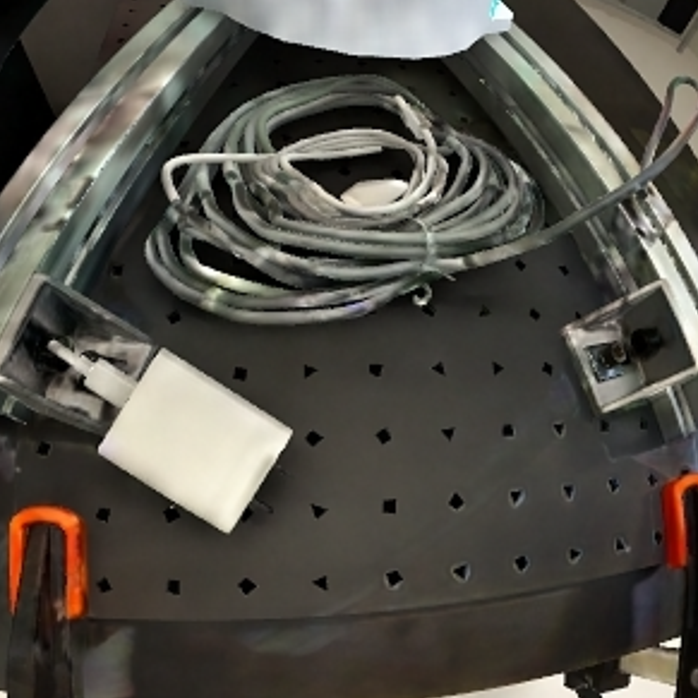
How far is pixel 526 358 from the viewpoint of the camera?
195 millimetres

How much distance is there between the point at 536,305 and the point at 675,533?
0.386ft

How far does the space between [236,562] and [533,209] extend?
20.8 centimetres

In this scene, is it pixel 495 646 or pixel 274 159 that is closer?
pixel 495 646

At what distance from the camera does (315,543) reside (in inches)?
6.00

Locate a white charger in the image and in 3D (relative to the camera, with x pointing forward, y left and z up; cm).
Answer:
[205, 454], at (13.2, 4.1, -3.0)

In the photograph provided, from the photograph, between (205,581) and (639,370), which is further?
(639,370)

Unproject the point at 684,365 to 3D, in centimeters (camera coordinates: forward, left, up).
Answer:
(16.8, -14.0, 0.0)

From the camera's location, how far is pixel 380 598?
0.148 metres

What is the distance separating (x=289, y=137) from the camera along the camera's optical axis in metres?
0.229

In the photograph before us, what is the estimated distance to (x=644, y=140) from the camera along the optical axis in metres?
0.314

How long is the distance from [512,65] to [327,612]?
272mm

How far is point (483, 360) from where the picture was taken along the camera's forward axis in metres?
0.191

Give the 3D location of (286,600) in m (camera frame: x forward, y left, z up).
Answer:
(0.143, 0.019, -0.083)

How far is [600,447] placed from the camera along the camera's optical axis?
0.186 m

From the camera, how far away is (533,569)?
16.1cm

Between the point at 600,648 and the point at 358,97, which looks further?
the point at 358,97

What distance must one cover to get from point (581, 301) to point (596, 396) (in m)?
0.051
